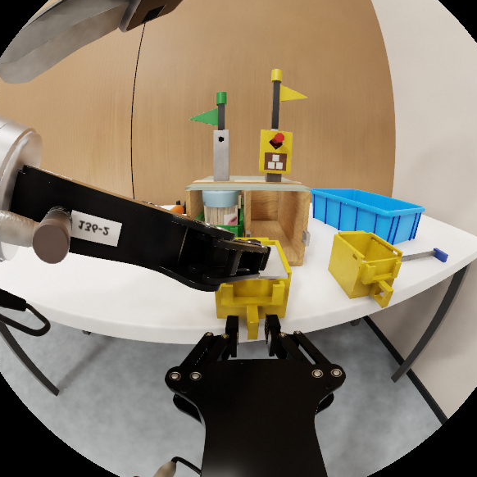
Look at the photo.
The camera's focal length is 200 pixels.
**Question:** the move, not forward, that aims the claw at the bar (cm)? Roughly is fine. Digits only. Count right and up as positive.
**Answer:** 26, 1

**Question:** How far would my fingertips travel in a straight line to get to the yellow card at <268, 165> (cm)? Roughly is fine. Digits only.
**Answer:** 18

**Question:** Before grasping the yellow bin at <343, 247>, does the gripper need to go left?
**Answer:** No.

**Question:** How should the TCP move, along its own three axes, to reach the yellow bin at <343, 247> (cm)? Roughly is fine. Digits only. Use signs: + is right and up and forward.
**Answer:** 10, 4, 6

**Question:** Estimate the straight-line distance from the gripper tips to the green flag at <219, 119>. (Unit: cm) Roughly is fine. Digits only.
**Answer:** 24

